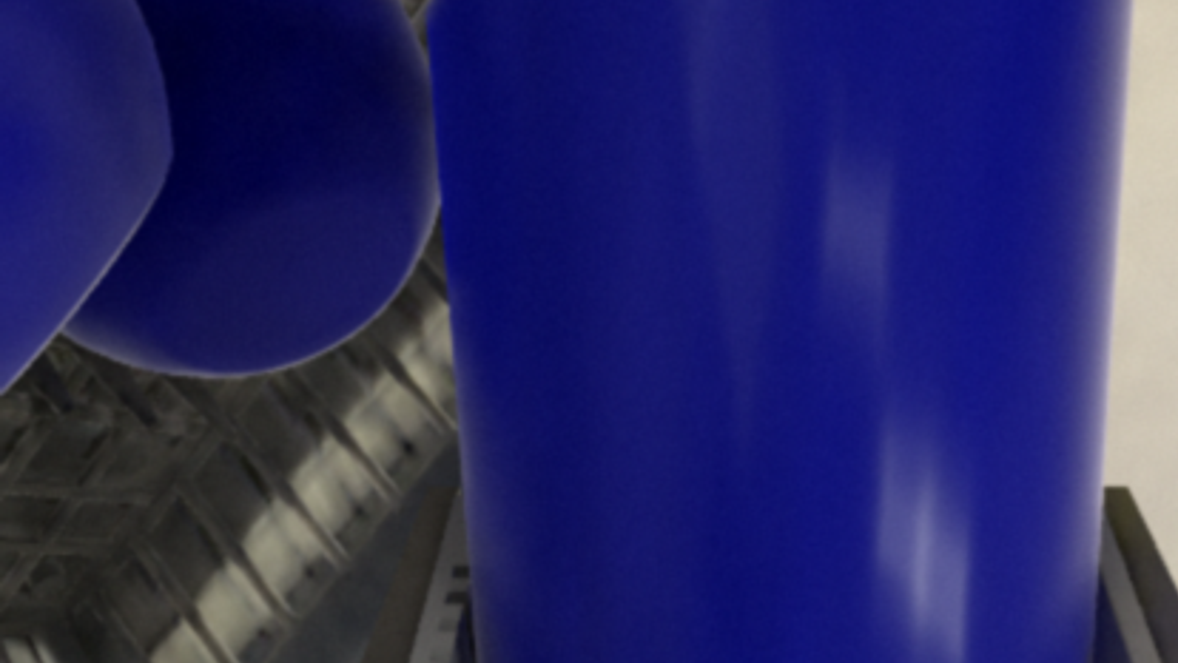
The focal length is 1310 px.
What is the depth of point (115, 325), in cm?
25.3
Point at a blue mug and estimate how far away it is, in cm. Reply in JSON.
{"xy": [863, 163], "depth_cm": 11.5}
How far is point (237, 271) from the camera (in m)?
0.25
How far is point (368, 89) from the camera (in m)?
0.26
